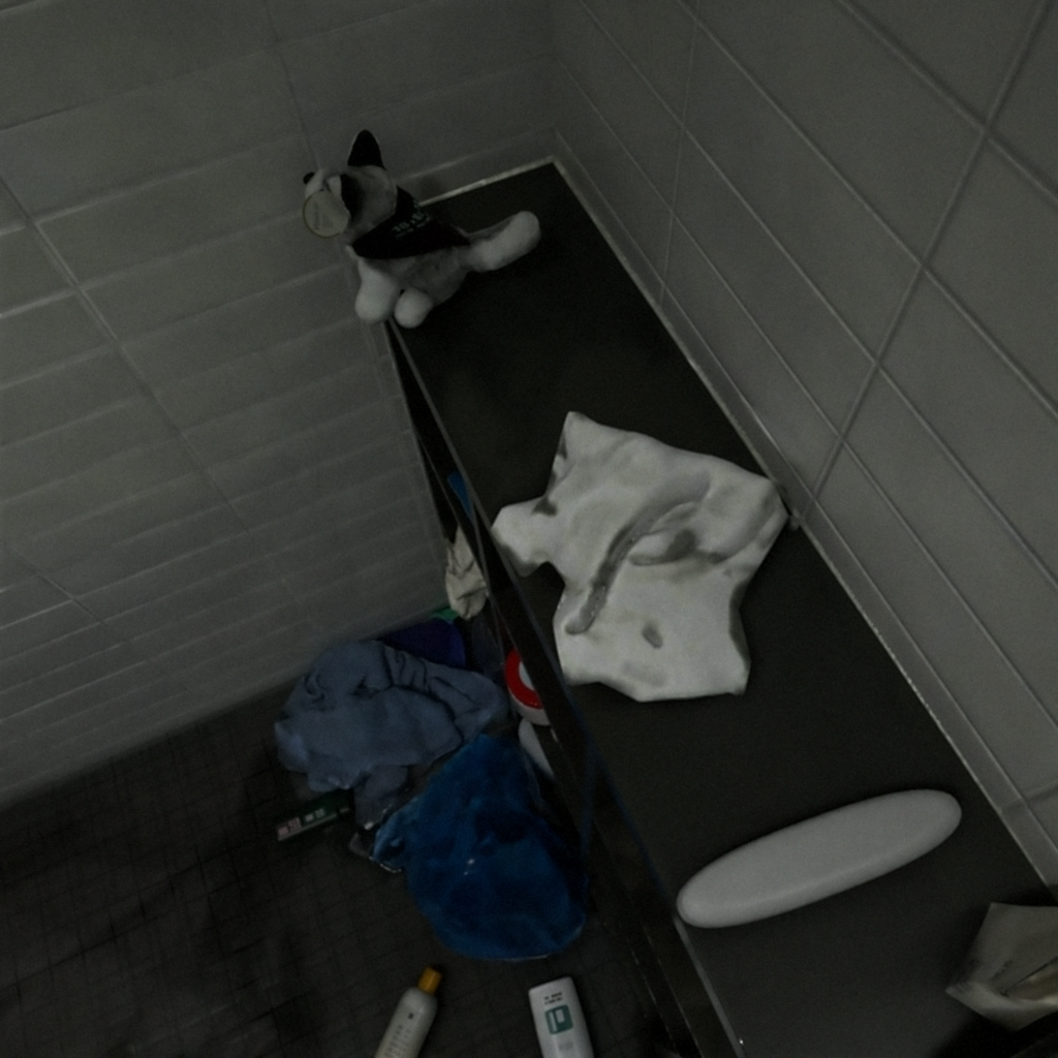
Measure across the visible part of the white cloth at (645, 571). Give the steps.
Real span: about 18.9 cm
Opposite edges: (494, 522), (740, 603)
Span in the image = sqrt((740 - 494)^2 + (603 - 522)^2) = 259 px
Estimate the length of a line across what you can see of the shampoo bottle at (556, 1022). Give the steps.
Real span: about 7.1 cm
Opposite edges: (536, 1028), (583, 1016)
Span in the image = sqrt((583 - 536)^2 + (1028 - 1016)^2) = 49 px
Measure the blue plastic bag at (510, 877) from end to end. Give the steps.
Real span: about 31.1 cm
Opposite edges: (428, 780), (567, 945)
Span in the image = sqrt((567 - 428)^2 + (945 - 780)^2) = 216 px
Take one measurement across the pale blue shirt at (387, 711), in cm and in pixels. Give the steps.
Real span: about 22.9 cm
Opposite edges: (366, 640), (403, 765)
Span in the image = sqrt((403 - 366)^2 + (765 - 640)^2) = 130 px
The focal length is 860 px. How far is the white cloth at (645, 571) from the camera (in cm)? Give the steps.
Depth = focal length * real span / span in the image = 860 * 18.9 / 259 = 62.8 cm
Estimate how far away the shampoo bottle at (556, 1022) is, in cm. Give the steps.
Depth = focal length * real span / span in the image = 860 * 7.1 / 49 = 124.6 cm
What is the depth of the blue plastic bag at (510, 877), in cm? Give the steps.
Depth = focal length * real span / span in the image = 860 * 31.1 / 216 = 123.8 cm
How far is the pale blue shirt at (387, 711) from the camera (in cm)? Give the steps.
Depth = focal length * real span / span in the image = 860 * 22.9 / 130 = 151.5 cm
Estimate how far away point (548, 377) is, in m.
0.720
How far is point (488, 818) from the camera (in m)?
1.157
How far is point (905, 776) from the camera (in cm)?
55.2
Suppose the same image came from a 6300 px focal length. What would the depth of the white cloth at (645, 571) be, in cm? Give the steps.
Depth = focal length * real span / span in the image = 6300 * 18.9 / 259 = 459.7 cm
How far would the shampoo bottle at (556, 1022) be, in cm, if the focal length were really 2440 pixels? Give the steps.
Depth = focal length * real span / span in the image = 2440 * 7.1 / 49 = 353.6 cm
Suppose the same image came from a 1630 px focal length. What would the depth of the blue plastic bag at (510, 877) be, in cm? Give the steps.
Depth = focal length * real span / span in the image = 1630 * 31.1 / 216 = 234.7 cm
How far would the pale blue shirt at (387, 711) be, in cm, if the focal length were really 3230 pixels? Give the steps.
Depth = focal length * real span / span in the image = 3230 * 22.9 / 130 = 569.0 cm
